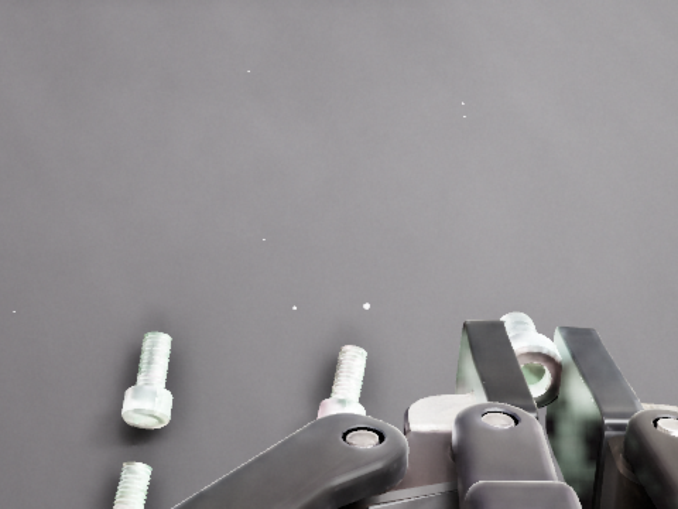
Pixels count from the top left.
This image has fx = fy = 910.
What distance is the bolt at pixel (156, 403) from the camera at? (Unit: cm) Return JSON. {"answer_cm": 23.5}
Using depth, how far is the point at (55, 416) from the bolt at pixel (156, 403)? (Unit: cm) Return JSON. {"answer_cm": 3.2}
Can you tell how far the point at (55, 416) is from the camera? (Unit: cm) Return JSON. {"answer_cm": 24.6}
What distance is the point at (304, 378) from the camera at? (Unit: cm) Return JSON. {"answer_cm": 25.1}
need distance the point at (400, 137) to the point at (304, 378)
(Unit: cm) Return JSON. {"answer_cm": 8.1}
How far off is the point at (622, 314) from whoever took this picture? (Unit: cm) Return JSON. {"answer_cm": 25.9}
Estimate depth: the point at (519, 260). (Unit: cm) Return JSON. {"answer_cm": 26.5}
